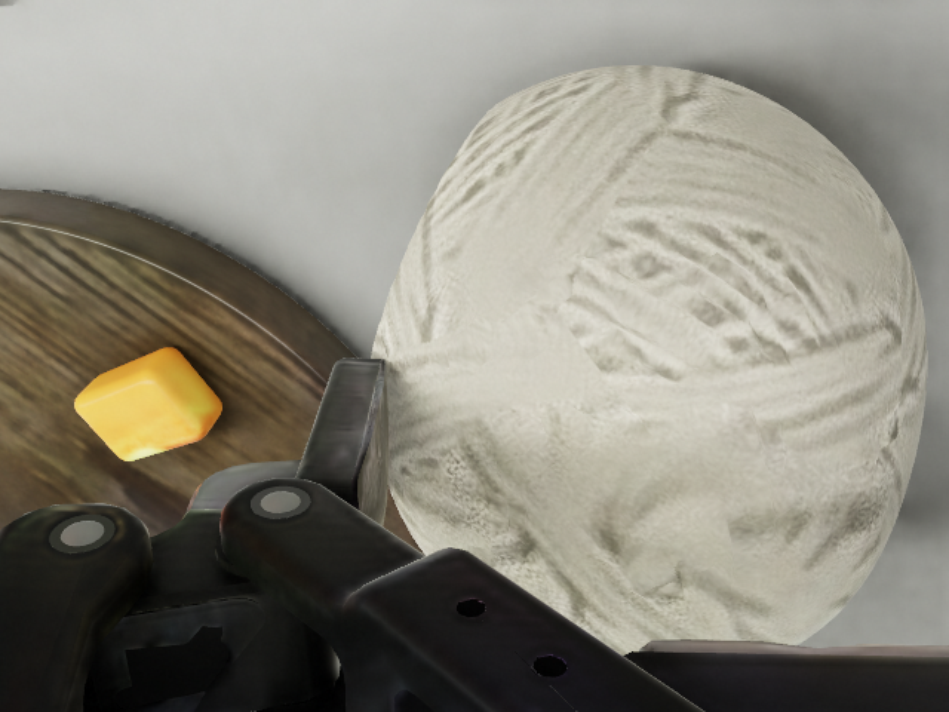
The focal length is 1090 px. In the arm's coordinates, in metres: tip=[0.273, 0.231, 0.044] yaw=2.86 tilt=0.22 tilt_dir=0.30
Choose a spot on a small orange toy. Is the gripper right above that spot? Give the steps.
Small orange toy: pixel (180, 414)
Where the gripper would land: (678, 296)
Gap right in the image ≈ -0.085 m
Gap up in the image ≈ -0.022 m
Image right, in the arm's axes = (cos(yaw), sin(yaw)) = (cos(2.86), sin(2.86)) = (-0.961, 0.278)
Image up, in the arm's axes = (-sin(yaw), cos(yaw)) = (-0.278, -0.961)
Move = gap right * image right + gap up * image up = -0.085 * (-0.961, 0.278) + (-0.022) * (-0.278, -0.961) = (0.088, -0.002) m
Target = tip + move = (0.273, 0.231) + (0.088, -0.002) = (0.361, 0.229) m
Length of the move = sqrt(0.088^2 + (-0.002)^2) = 0.088 m
Lined up (within 0.02 m)? 0.088 >= 0.02, so no
